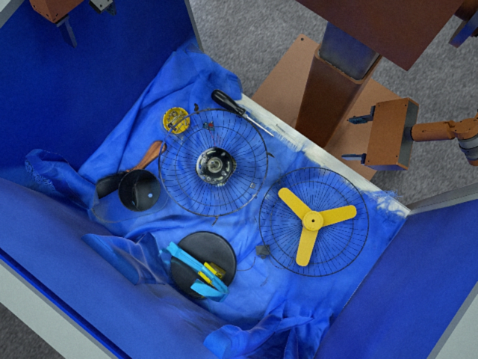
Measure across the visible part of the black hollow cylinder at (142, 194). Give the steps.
Real size ≈ 12.8 cm
Edges: (130, 171), (152, 213)
Size in pixels = √((152 - 130)² + (213 - 171)²) = 47 px
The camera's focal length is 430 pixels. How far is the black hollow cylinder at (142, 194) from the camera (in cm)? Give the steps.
Depth = focal length × real size / size in pixels = 430 × 12.8 / 47 = 117.1 cm
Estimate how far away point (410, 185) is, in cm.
187.5
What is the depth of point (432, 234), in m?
0.849
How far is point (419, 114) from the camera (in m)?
1.925
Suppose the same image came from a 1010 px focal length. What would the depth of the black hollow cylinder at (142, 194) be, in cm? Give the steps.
Depth = focal length × real size / size in pixels = 1010 × 12.8 / 47 = 275.1 cm
